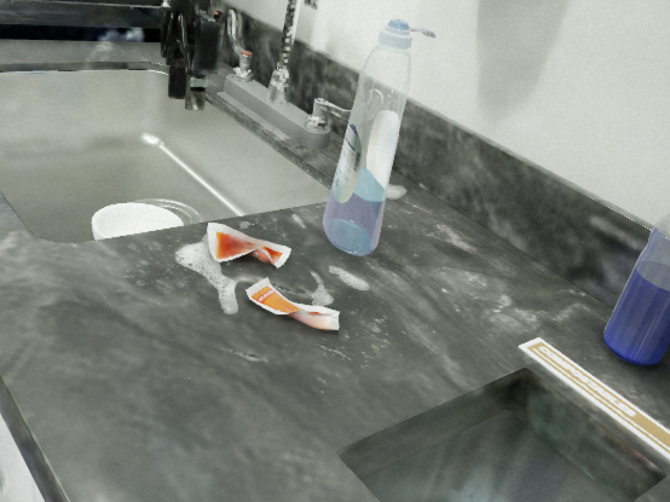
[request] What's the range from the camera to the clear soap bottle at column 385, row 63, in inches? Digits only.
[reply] 27.6
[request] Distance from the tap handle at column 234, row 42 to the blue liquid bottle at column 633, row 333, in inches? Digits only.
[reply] 31.2
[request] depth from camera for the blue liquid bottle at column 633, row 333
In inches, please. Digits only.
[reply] 27.5
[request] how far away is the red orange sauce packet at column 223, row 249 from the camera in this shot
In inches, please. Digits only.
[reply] 28.6
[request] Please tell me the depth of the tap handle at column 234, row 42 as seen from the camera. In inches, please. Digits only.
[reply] 46.9
